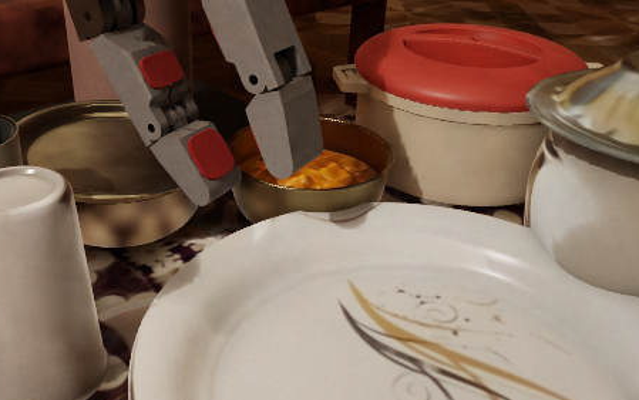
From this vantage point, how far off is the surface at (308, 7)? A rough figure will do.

148 cm

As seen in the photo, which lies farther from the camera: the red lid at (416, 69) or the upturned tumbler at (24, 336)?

The red lid

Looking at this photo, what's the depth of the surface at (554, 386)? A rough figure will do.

39 cm

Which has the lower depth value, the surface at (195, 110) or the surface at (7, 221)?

The surface at (7, 221)

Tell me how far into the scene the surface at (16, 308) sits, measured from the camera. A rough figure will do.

32 cm

